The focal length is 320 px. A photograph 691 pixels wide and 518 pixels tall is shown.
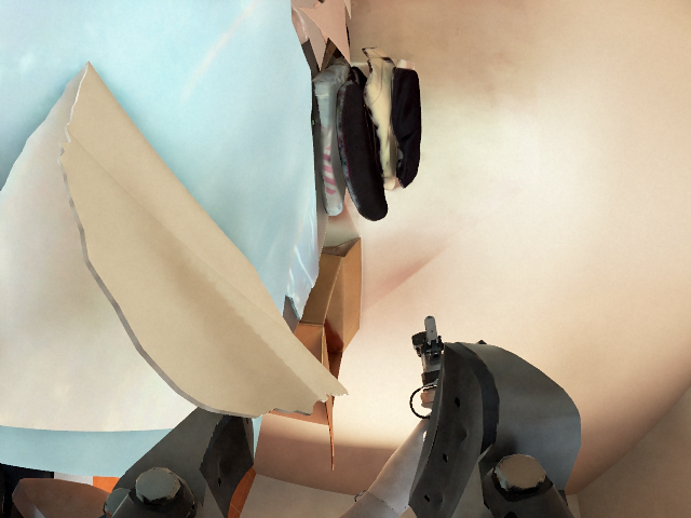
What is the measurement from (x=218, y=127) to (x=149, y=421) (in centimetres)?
19.6

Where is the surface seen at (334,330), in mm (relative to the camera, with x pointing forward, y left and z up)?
(848, 31, -194)

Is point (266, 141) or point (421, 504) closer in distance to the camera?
point (421, 504)

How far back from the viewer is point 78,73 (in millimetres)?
81

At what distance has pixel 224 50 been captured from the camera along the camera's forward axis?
0.183 metres

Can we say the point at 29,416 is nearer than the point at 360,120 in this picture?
Yes

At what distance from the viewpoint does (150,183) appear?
106mm

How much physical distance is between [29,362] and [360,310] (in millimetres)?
885

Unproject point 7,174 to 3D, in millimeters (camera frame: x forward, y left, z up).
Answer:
(63, 118, 30)

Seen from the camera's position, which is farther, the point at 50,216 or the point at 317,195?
the point at 317,195

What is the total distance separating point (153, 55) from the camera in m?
0.122

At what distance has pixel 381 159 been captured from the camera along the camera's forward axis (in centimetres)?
51.7

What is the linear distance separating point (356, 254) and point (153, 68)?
702 millimetres

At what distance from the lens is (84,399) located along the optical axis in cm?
10.0

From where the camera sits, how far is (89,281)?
10.7 cm

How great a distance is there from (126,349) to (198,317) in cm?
11.9

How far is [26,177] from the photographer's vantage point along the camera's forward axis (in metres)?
0.070
